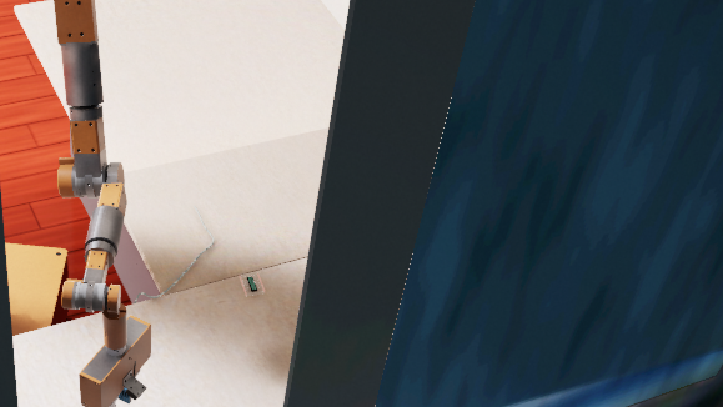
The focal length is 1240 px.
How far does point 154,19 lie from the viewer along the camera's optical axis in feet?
10.633

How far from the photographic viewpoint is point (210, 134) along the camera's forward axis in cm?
293.4

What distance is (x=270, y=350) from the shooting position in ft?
8.100

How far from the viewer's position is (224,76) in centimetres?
310.4

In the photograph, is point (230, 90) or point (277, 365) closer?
point (277, 365)

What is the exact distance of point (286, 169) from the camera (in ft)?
9.451

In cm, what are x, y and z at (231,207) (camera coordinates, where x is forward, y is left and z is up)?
(275.8, 29.0, -0.9)

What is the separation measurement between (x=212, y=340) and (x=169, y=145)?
604 millimetres

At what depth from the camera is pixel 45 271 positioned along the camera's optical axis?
9.949ft

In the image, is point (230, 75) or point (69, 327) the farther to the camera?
point (230, 75)

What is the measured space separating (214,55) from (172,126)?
0.308 m

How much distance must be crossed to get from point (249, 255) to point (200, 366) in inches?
13.01

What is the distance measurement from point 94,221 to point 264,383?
500 millimetres

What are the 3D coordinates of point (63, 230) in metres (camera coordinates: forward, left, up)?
(3.506, 0.852, -0.076)

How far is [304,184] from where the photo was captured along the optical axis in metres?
2.851

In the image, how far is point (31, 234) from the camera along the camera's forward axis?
11.408 feet

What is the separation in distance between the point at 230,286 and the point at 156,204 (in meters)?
0.291

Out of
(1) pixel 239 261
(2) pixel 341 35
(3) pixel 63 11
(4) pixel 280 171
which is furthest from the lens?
(2) pixel 341 35

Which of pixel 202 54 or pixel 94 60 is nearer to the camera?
pixel 94 60

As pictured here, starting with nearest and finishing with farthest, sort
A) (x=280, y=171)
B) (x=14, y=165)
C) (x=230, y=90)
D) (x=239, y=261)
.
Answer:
(x=239, y=261)
(x=280, y=171)
(x=230, y=90)
(x=14, y=165)

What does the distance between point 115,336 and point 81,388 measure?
0.117 metres

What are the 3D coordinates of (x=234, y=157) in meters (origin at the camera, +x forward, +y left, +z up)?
(2.883, 0.297, 0.106)

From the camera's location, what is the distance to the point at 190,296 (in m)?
2.543
